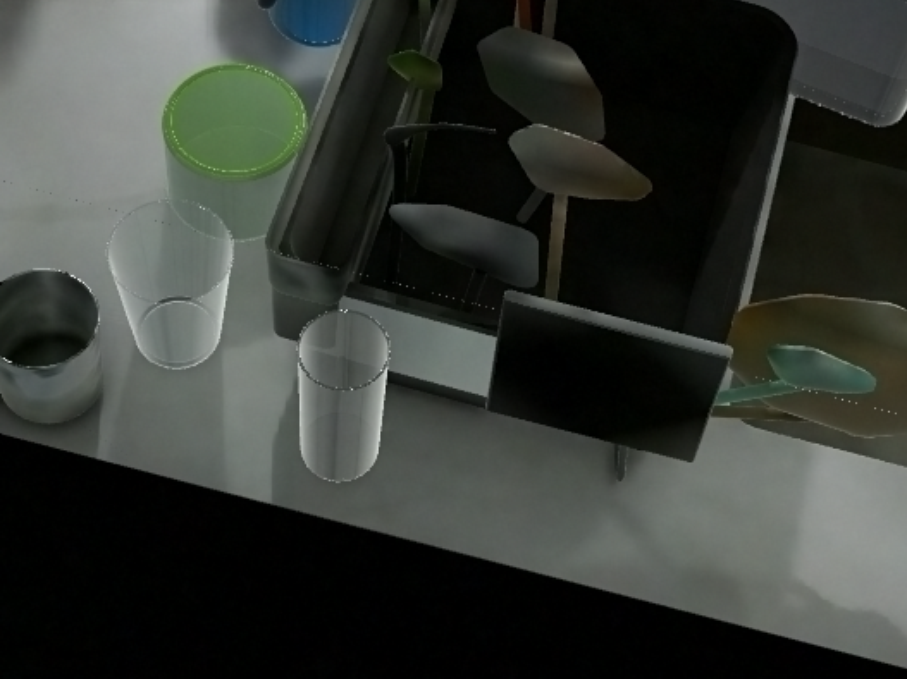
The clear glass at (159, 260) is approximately six centimetres in width.
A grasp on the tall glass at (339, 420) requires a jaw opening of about five centimetres.
